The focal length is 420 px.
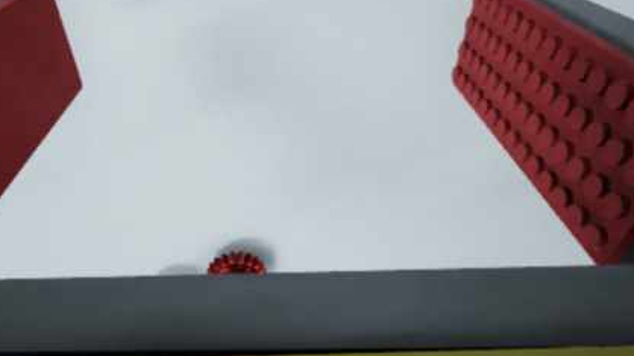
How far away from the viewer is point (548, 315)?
2.3 cm

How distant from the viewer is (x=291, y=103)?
0.137 metres

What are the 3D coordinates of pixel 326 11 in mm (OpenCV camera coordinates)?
(2, -46, 123)

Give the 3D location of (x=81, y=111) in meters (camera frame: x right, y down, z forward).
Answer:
(-0.073, -0.020, 0.126)

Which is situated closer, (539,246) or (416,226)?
(416,226)

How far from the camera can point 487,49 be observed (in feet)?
0.279

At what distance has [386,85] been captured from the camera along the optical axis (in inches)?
5.50

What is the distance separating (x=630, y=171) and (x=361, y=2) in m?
0.090

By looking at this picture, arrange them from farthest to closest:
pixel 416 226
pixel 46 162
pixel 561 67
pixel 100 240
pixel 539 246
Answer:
1. pixel 539 246
2. pixel 416 226
3. pixel 100 240
4. pixel 46 162
5. pixel 561 67

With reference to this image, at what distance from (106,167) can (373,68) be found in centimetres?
9.3

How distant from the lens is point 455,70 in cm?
9.6

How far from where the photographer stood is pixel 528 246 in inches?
7.80

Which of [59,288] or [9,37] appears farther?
[9,37]

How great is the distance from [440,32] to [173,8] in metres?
0.077

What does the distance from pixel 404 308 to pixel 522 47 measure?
0.065 meters

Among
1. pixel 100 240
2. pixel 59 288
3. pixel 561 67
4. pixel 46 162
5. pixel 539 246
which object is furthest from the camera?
pixel 539 246

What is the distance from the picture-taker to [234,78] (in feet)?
0.423

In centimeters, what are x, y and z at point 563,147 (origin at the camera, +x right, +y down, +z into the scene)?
(3.3, -0.4, 6.2)

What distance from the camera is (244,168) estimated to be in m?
0.148

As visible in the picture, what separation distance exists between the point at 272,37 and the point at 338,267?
10.3 cm

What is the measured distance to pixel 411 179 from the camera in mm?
164

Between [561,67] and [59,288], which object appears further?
[561,67]
